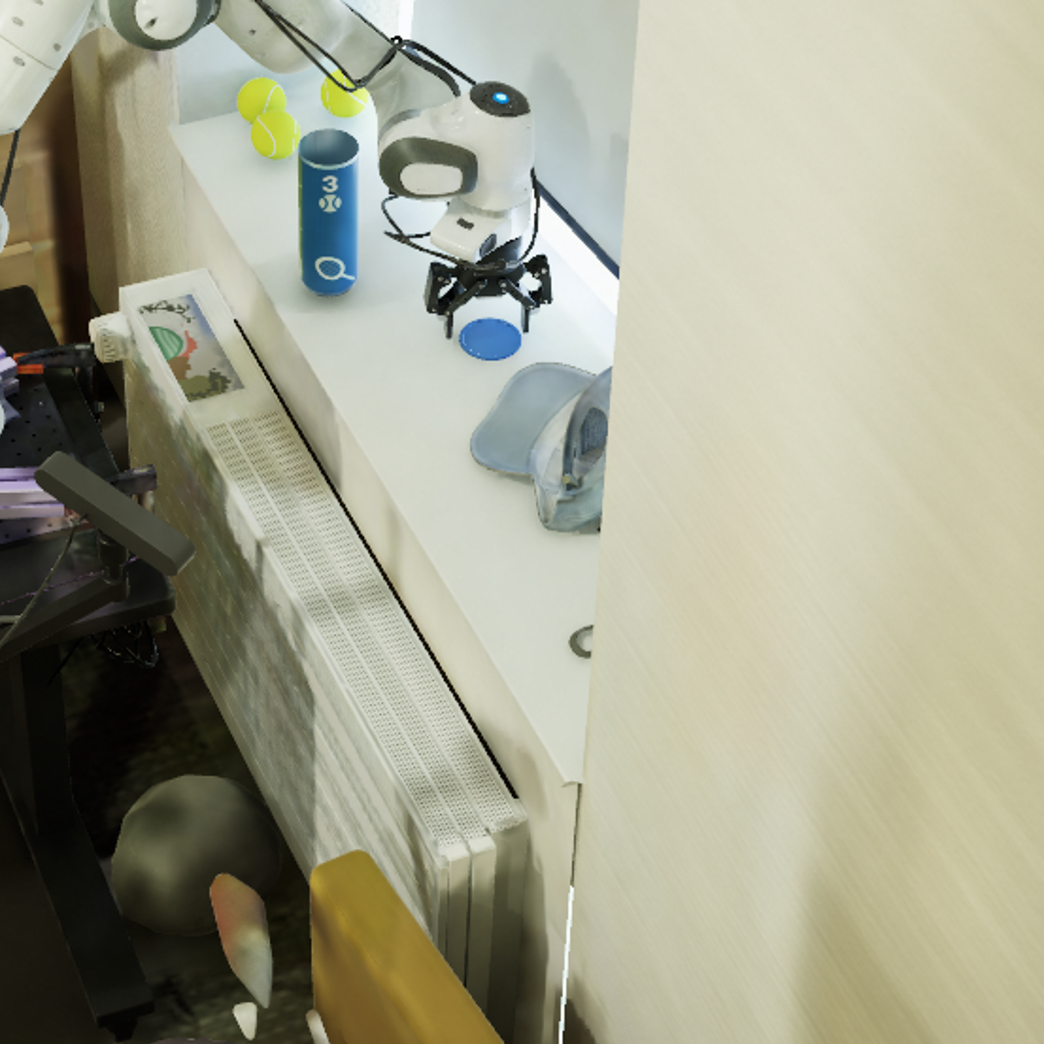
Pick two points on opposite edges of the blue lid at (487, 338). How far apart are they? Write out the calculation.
True size ≈ 7.5 cm
Edge pixels: (458, 338), (521, 338)
Size in pixels = 521 - 458 = 63 px
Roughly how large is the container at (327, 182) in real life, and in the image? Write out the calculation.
True size ≈ 20.9 cm
Edge pixels: (328, 128), (328, 296)
Size in pixels = 296 - 128 = 168 px
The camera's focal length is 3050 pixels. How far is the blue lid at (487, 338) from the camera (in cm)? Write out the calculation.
Depth = focal length * true size / size in pixels = 3050 * 7.5 / 63 = 363.1 cm
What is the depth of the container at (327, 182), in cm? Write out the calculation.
Depth = focal length * true size / size in pixels = 3050 * 20.9 / 168 = 379.4 cm
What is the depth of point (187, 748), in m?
4.24
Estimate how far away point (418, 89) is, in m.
3.49
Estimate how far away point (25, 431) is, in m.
3.59
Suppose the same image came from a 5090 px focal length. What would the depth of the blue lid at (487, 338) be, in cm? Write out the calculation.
Depth = focal length * true size / size in pixels = 5090 * 7.5 / 63 = 606.0 cm
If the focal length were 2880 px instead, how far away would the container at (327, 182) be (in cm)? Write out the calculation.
Depth = focal length * true size / size in pixels = 2880 * 20.9 / 168 = 358.3 cm
